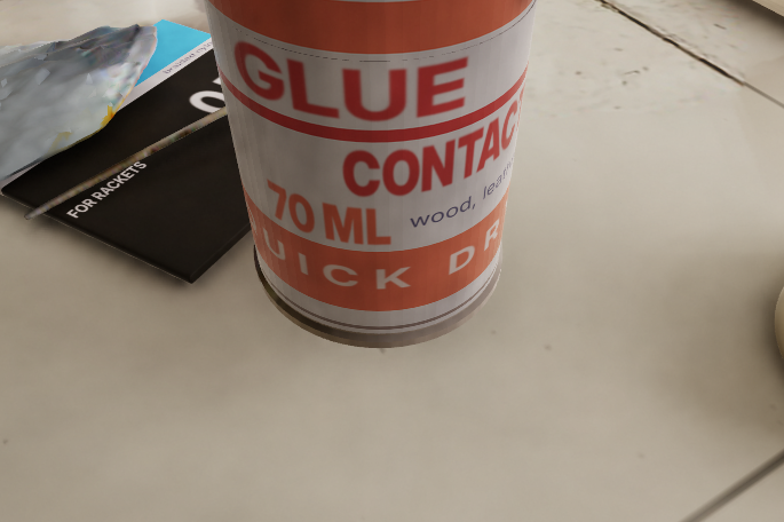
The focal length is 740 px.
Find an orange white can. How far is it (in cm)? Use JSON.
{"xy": [432, 166], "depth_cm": 14.5}
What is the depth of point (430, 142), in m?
0.140
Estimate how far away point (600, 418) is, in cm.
20.8
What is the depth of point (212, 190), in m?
0.270
